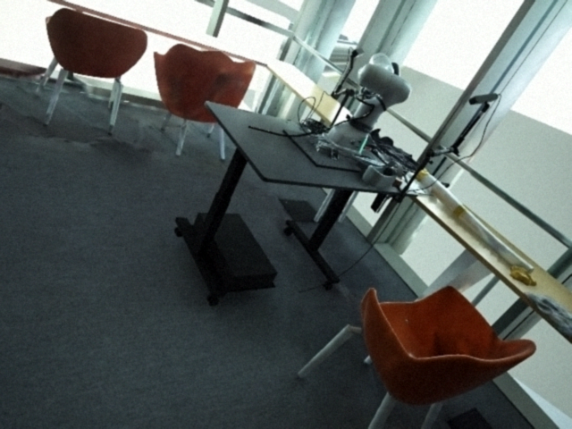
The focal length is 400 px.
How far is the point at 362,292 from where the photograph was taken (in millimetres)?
2449

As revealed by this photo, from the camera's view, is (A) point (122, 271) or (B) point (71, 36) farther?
(B) point (71, 36)

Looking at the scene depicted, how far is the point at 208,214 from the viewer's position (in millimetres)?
1841

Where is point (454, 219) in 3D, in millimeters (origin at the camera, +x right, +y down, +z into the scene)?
(881, 26, 2081)

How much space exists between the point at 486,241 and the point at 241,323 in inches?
49.49

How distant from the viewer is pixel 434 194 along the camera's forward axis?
219.0 cm

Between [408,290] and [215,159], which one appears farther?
[215,159]

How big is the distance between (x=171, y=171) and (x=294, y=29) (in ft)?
6.807

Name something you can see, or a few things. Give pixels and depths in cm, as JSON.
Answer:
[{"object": "plastic bag", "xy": [560, 314], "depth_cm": 163.3}, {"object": "light gray holder", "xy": [380, 179], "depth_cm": 180.1}, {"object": "chair", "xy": [422, 362], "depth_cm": 113.7}]

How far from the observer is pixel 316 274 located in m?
2.402

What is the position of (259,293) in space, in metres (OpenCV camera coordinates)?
(-0.136, 0.409, 2.057)

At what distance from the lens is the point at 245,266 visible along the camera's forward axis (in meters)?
1.859

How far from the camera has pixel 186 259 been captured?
6.677 ft

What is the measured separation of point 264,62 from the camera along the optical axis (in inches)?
128.59

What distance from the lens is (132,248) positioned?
1939 mm

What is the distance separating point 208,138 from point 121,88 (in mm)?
895

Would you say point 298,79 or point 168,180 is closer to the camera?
point 168,180

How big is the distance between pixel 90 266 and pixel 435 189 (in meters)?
1.775
